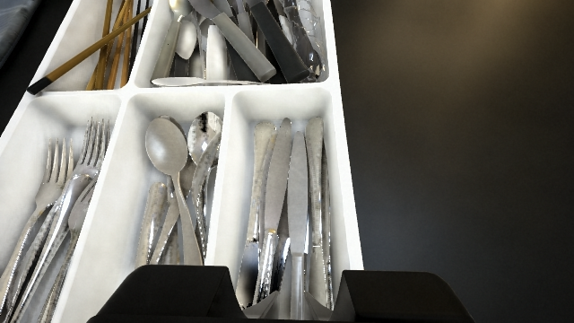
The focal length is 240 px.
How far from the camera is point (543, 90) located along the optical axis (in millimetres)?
252

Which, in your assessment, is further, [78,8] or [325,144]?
[78,8]

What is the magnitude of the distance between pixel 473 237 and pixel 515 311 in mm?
54

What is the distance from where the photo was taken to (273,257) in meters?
0.19

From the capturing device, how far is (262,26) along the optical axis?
9.94 inches

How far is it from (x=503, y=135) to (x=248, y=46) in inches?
10.45

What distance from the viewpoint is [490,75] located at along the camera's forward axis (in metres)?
0.26

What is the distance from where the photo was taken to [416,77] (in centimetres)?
26.5

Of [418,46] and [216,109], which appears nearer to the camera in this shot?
[216,109]

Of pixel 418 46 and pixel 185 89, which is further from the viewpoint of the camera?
pixel 418 46

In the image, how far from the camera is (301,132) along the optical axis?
0.23 metres

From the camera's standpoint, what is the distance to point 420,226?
0.20 meters

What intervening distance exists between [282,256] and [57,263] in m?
0.18

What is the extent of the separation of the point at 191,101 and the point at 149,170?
0.08 meters

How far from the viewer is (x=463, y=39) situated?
285mm

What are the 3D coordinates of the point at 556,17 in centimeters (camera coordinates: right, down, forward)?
(33.1, -17.7, 29.4)

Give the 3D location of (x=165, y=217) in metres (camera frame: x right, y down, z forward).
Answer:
(-0.106, 0.049, 0.209)
